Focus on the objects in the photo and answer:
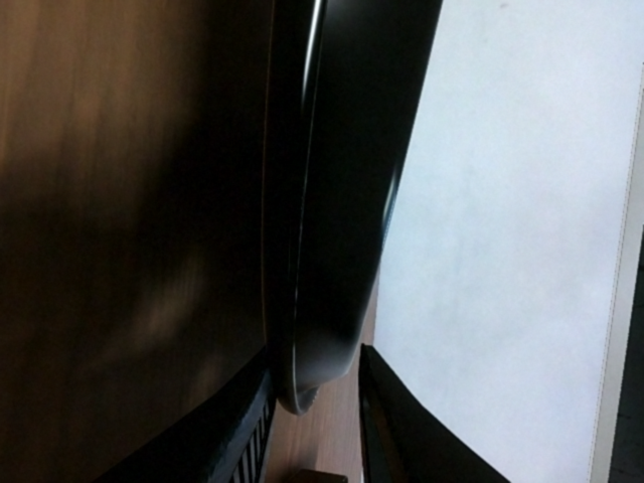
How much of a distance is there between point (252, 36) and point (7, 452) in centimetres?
18.9

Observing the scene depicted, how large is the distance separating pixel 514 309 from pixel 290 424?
0.43m

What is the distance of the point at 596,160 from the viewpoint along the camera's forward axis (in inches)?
17.09

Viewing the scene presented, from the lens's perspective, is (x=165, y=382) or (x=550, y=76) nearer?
(x=165, y=382)

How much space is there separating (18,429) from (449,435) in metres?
0.11

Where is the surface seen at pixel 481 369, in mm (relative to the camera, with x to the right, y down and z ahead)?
(281, 226, 499)

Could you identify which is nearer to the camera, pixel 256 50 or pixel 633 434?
pixel 256 50

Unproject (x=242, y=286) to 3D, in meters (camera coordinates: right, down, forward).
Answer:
(-0.046, 0.026, 0.164)

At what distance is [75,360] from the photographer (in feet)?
0.29

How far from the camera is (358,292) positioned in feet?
0.24

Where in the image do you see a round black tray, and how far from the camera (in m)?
(317, 201), 0.055 m

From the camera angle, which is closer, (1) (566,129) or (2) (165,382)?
(2) (165,382)

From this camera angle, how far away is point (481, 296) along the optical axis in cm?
49.7

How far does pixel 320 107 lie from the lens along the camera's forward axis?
1.89 inches

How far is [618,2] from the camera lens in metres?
0.42

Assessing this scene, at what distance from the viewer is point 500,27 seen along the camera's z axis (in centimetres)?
47.9

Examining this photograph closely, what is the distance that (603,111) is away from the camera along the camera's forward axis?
0.43 metres

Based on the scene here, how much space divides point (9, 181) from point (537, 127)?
1.990 feet
